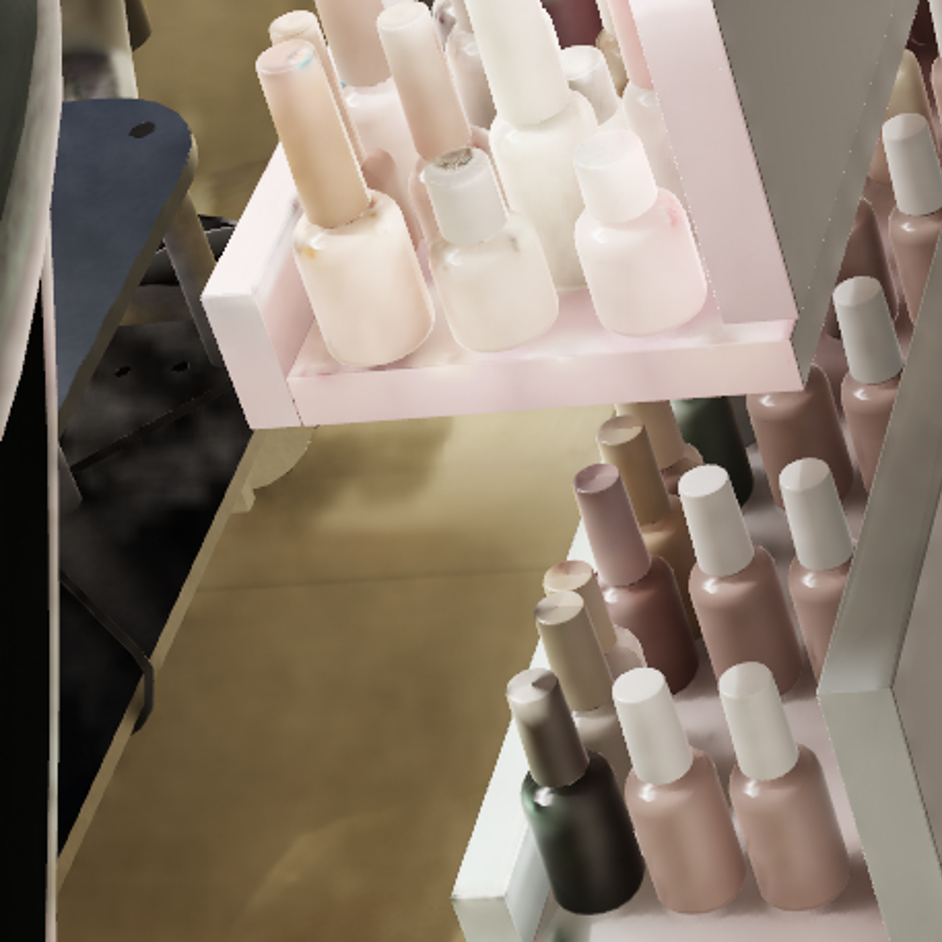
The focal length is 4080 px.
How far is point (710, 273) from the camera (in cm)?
93.9
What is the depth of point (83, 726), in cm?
179.8
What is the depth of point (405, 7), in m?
0.956
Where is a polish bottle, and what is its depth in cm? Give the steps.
Location: (382, 320)
Opposite edges: (282, 43), (391, 362)
Span in the image = √((391 - 282)² + (362 - 43)²) = 337 px
Physical span ≈ 8.2 cm
Distance = focal length · physical span / span in the image = 4080 · 8.2 / 337 = 99.3 cm
